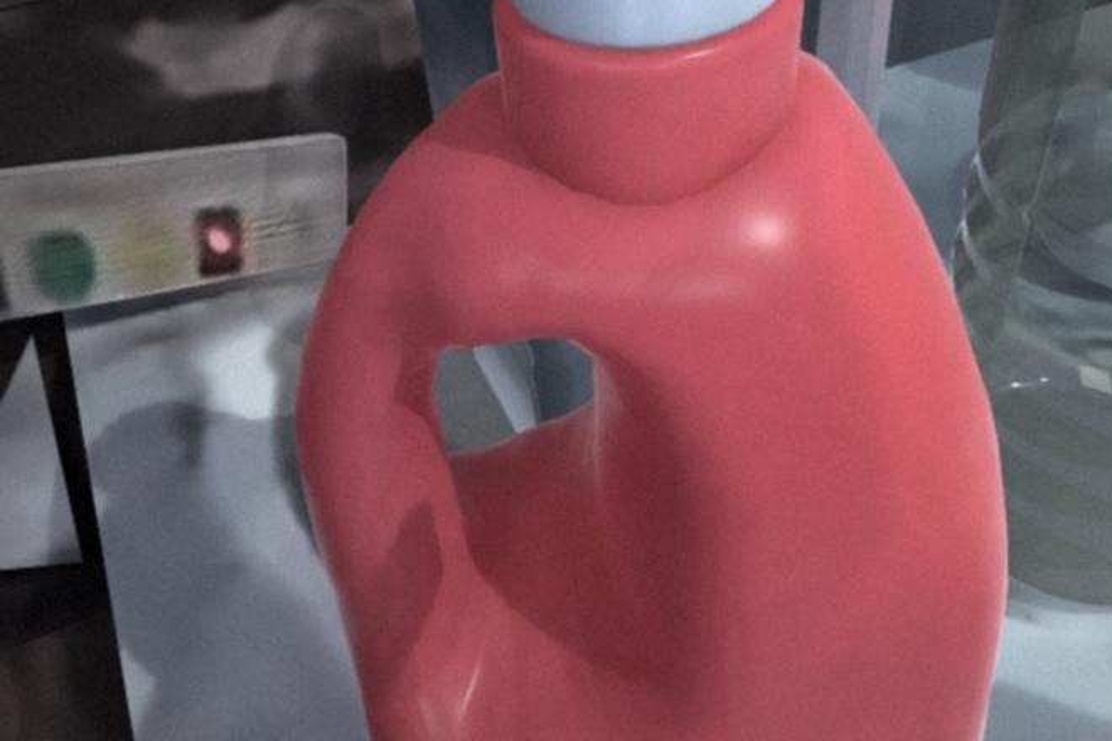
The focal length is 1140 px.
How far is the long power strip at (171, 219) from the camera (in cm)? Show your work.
Actual size ≈ 5.3 cm
Edges: (164, 151), (180, 289)
Size in pixels = √((180 - 164)² + (289 - 151)²) = 139 px
Distance = focal length × actual size / size in pixels = 1140 × 5.3 / 139 = 43.5 cm
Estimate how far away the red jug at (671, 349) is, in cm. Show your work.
Actual size ≈ 10.1 cm
Edges: (302, 349), (972, 349)
Size in pixels = 972 - 302 = 670 px
Distance = focal length × actual size / size in pixels = 1140 × 10.1 / 670 = 17.2 cm
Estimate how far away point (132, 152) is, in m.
0.435
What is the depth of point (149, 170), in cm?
40.6
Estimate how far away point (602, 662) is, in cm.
19.9
